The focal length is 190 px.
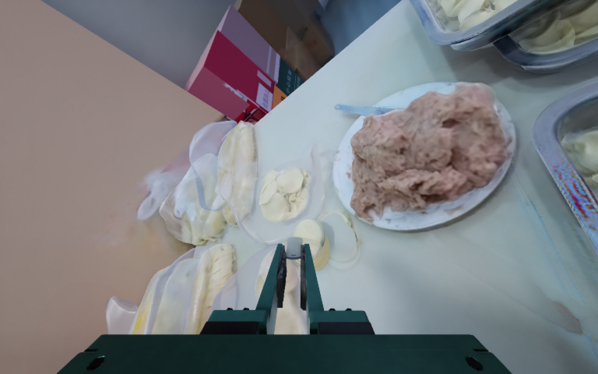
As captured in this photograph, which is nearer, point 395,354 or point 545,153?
point 395,354

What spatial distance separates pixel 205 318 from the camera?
0.416m

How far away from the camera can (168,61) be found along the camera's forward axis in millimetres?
1163

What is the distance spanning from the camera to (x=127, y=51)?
39.56 inches

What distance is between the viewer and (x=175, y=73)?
1.174m

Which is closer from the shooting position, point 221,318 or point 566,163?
point 221,318

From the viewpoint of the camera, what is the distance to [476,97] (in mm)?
188

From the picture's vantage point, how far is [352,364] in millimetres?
64

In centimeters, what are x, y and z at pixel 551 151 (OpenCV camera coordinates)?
(20.9, -2.9, 15.5)

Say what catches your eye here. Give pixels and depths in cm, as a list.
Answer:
- metal tray [518, 54]: 19.7 cm
- pink meat filling [404, 166]: 23.3 cm
- white plate [344, 146]: 35.9 cm

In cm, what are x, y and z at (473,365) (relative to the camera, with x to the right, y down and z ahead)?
(6.0, 6.1, 6.4)

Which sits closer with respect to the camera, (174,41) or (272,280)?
(272,280)

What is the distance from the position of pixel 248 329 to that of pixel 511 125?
0.306 metres

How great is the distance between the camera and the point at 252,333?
78 mm

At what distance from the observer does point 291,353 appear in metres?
0.067

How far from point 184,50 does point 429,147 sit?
1664 millimetres

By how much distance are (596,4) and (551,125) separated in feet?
0.459

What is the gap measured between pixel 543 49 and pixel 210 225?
71.7 centimetres
